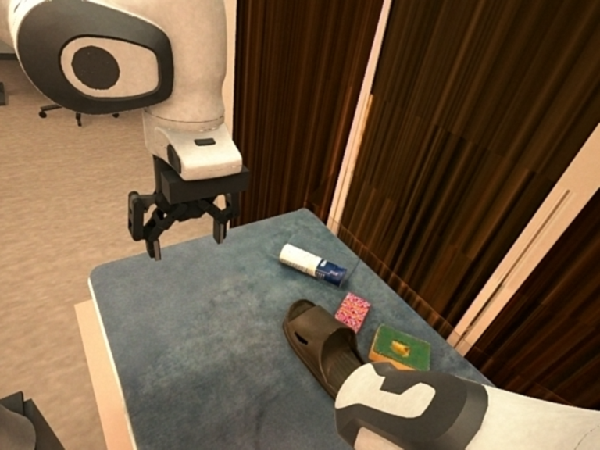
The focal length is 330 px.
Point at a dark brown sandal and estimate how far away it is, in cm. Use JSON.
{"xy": [336, 339], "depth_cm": 71.9}
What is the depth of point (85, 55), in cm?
25.3
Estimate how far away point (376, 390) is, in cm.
31.5
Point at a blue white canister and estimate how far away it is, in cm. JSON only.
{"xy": [307, 260], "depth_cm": 86.8}
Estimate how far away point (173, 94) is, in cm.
31.9
